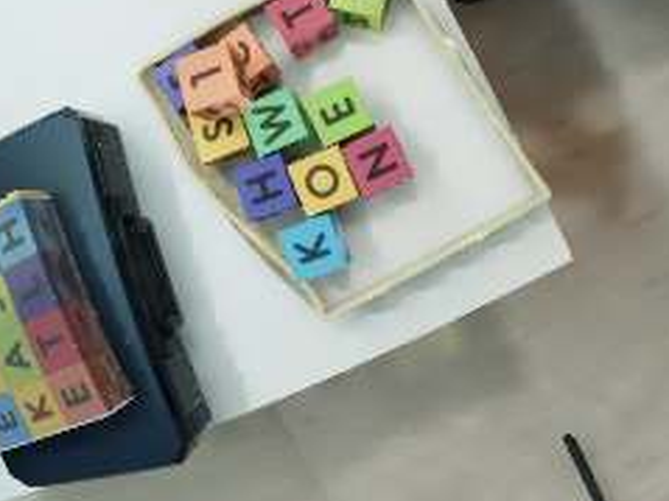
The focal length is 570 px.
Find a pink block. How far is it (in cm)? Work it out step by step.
Position in the image: (368, 158)
Endpoints: (364, 137), (389, 187)
Size in the image = sqrt((389 - 364)^2 + (187 - 137)^2) = 56 px
Physical size ≈ 5.0 cm
Distance = focal length * physical size / size in the image = 570 * 5.0 / 56 = 50.9 cm
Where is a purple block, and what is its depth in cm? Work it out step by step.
Position in the image: (258, 200)
Endpoints: (259, 159), (277, 214)
Size in the image = sqrt((277 - 259)^2 + (214 - 159)^2) = 58 px
Physical size ≈ 5.2 cm
Distance = focal length * physical size / size in the image = 570 * 5.2 / 58 = 51.1 cm
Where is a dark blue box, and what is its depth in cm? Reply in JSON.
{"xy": [93, 222], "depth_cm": 45.3}
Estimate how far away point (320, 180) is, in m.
0.497
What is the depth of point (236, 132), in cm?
49.7
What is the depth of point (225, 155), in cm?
49.8
